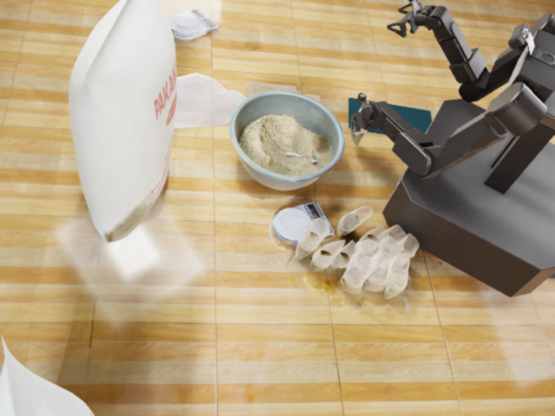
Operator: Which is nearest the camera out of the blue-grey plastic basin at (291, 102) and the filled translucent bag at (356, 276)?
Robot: filled translucent bag
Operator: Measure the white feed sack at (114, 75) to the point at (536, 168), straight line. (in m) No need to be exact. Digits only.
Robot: 1.6
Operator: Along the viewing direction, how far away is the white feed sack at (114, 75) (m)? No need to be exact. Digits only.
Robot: 1.6
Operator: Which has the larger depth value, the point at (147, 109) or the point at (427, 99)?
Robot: point at (427, 99)
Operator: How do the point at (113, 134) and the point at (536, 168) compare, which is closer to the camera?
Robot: point at (113, 134)
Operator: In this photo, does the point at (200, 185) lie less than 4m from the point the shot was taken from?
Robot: Yes.
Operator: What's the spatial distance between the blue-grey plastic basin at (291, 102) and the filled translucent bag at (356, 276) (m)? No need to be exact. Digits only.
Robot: 0.8
